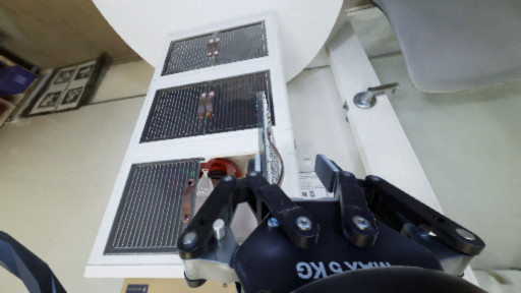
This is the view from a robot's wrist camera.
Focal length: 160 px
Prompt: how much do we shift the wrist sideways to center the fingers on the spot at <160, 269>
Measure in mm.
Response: 220 millimetres to the left

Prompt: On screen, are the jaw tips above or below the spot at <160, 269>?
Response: above

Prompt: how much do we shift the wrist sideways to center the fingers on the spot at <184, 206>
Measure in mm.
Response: 187 millimetres to the left

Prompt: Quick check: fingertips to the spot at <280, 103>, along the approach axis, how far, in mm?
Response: 276 millimetres

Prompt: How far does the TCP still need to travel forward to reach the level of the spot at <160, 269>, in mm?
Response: 51 millimetres

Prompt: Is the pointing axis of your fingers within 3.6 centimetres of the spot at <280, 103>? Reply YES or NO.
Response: NO

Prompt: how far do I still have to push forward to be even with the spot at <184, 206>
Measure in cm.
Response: 12.1 centimetres

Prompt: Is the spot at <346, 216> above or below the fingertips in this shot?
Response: below

